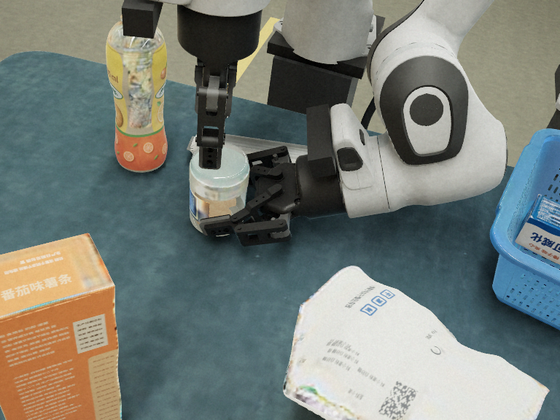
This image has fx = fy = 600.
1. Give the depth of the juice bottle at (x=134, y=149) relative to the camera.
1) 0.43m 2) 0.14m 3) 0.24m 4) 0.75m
4
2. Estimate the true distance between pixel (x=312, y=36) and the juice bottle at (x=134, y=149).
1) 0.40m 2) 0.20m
1
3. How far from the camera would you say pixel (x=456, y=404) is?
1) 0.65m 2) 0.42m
2
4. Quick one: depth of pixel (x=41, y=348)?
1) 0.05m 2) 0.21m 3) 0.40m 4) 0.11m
3
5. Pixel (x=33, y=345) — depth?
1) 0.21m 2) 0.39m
2
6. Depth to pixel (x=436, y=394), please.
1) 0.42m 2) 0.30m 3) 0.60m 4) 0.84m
1
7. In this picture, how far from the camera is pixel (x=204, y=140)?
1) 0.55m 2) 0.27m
1
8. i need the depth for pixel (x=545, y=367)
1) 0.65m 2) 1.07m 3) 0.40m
1
